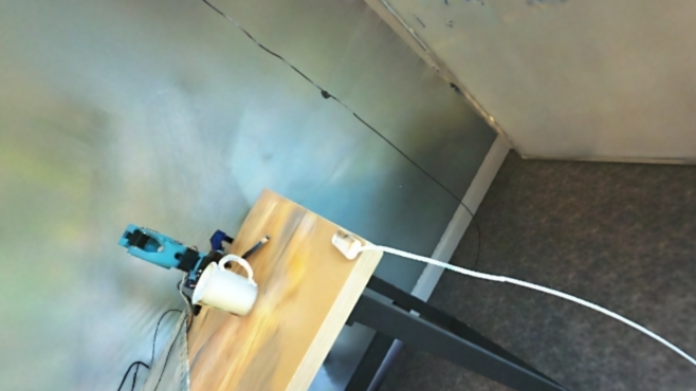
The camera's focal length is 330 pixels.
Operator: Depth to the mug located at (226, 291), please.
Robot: 23 in.
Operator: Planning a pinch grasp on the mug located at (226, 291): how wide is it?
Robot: 5 in.
